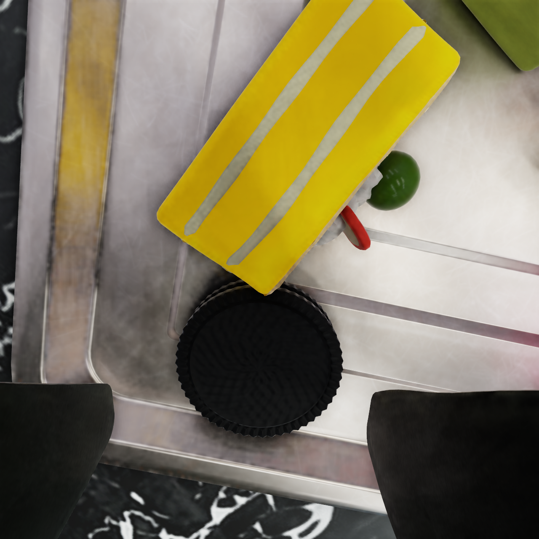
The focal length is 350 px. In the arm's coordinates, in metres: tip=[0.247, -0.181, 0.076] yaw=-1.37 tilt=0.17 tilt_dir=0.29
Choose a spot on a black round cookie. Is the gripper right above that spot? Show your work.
Black round cookie: at (278, 363)
Going straight down, the gripper lands at: (253, 347)
Offset right in the picture ≈ 0.007 m
Offset up in the picture ≈ -0.005 m
Picture right, in the arm's axes = (cos(yaw), sin(yaw)) = (cos(-1.37), sin(-1.37)) = (0.199, -0.980)
Picture up, in the arm's axes = (-sin(yaw), cos(yaw)) = (0.980, 0.199)
Move = offset right × picture right + offset up × picture up = 0.007 × (0.199, -0.980) + (-0.005) × (0.980, 0.199) = (-0.004, -0.008) m
Target = tip + move = (0.247, -0.181) + (-0.004, -0.008) = (0.243, -0.189) m
Distance to move = √((-0.004)² + (-0.008)²) = 0.009 m
Lined up (within 0.02 m)? 0.009 < 0.02, so yes
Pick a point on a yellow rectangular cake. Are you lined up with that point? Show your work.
Yellow rectangular cake: at (342, 68)
Going straight down, the gripper lands at: (253, 347)
Offset right in the picture ≈ 0.020 m
Offset up in the picture ≈ 0.066 m
Picture right, in the arm's axes = (cos(yaw), sin(yaw)) = (cos(-1.37), sin(-1.37)) = (0.199, -0.980)
Picture up, in the arm's axes = (-sin(yaw), cos(yaw)) = (0.980, 0.199)
Move = offset right × picture right + offset up × picture up = 0.020 × (0.199, -0.980) + 0.066 × (0.980, 0.199) = (0.069, -0.006) m
Target = tip + move = (0.247, -0.181) + (0.069, -0.006) = (0.316, -0.187) m
Distance to move = √(0.069² + (-0.006)²) = 0.069 m
Lined up (within 0.02 m)? 0.069 ≥ 0.02, so no
